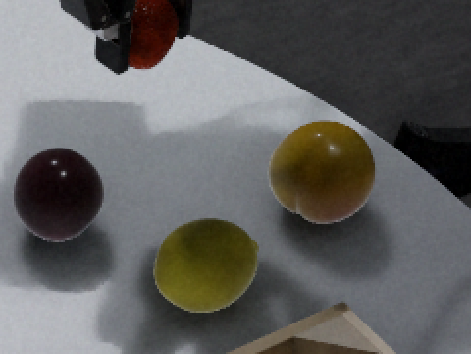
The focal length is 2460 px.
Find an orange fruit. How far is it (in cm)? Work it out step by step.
Pixel: (338, 158)
Opposite edges: (276, 147), (370, 194)
Size in the image = √((370 − 276)² + (194 − 147)²) = 105 px
True size ≈ 6.1 cm
Depth = focal length × true size / size in the image = 2460 × 6.1 / 105 = 142.9 cm
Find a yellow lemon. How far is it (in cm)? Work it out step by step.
Pixel: (201, 284)
Opposite edges: (184, 308), (227, 221)
Size in the image = √((227 − 184)² + (308 − 221)²) = 97 px
True size ≈ 5.4 cm
Depth = focal length × true size / size in the image = 2460 × 5.4 / 97 = 136.9 cm
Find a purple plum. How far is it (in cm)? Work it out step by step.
Pixel: (63, 211)
Opposite edges: (25, 226), (90, 161)
Size in the image = √((90 − 25)² + (226 − 161)²) = 92 px
True size ≈ 5.2 cm
Depth = focal length × true size / size in the image = 2460 × 5.2 / 92 = 139.0 cm
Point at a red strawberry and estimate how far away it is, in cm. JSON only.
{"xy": [148, 50], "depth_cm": 137.8}
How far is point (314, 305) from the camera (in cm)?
139.6
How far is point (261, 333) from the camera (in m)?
1.38
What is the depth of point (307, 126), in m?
1.43
